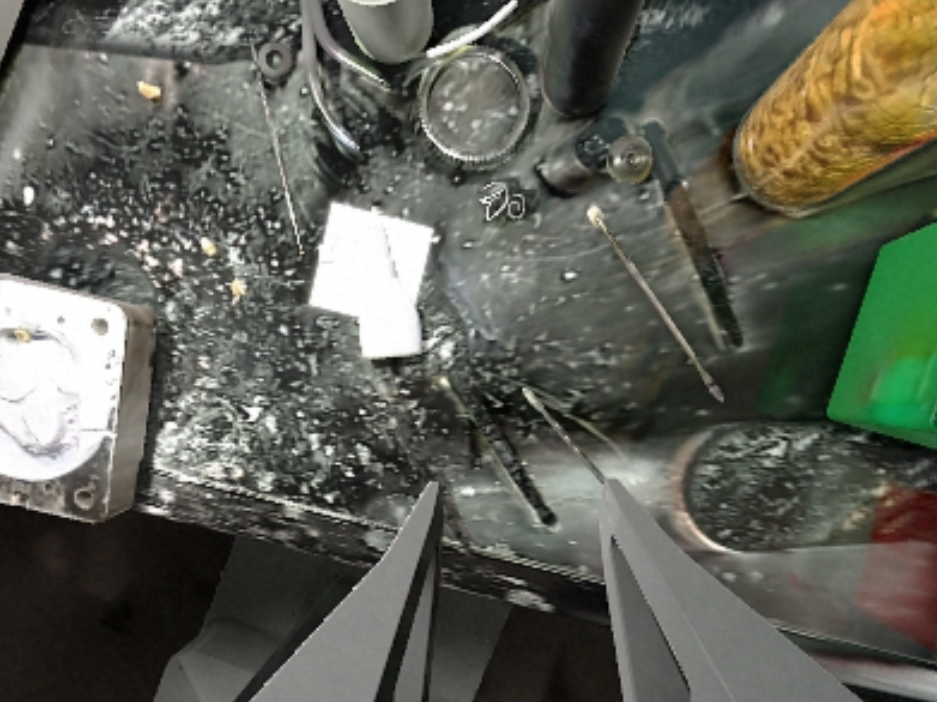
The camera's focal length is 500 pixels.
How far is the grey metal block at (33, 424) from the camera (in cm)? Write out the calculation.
Actual span: about 14.1 cm
Edge pixels: (24, 505), (51, 285)
Span in pixels = sqrt((51 - 24)^2 + (505 - 285)^2) = 222 px
Distance from the camera = focal length * actual span / span in pixels = 500 * 14.1 / 222 = 31.8 cm
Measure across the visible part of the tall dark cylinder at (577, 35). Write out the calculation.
Actual span: about 4.5 cm
Edge pixels: (546, 30), (627, 44)
Span in pixels = sqrt((627 - 546)^2 + (44 - 30)^2) = 82 px
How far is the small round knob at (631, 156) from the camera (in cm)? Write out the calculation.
Actual span: about 3.1 cm
Edge pixels: (612, 177), (646, 142)
Span in pixels = sqrt((646 - 612)^2 + (177 - 142)^2) = 49 px
Distance from the camera = focal length * actual span / span in pixels = 500 * 3.1 / 49 = 31.6 cm
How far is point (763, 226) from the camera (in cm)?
33.8
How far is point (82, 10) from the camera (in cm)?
32.8
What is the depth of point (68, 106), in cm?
33.3
